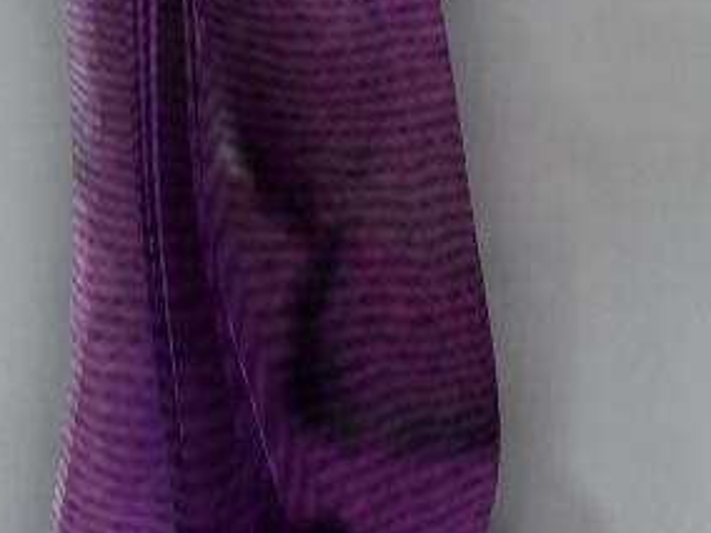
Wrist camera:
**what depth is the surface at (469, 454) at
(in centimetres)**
Approx. 14.4 centimetres

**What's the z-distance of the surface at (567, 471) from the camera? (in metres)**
Approx. 0.173 metres

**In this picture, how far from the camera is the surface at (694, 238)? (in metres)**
Approx. 0.174 metres

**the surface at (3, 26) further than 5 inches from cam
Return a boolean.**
True

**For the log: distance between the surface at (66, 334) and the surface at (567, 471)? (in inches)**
Approx. 2.4 inches

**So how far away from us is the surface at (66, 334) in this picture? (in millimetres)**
Approx. 169 millimetres

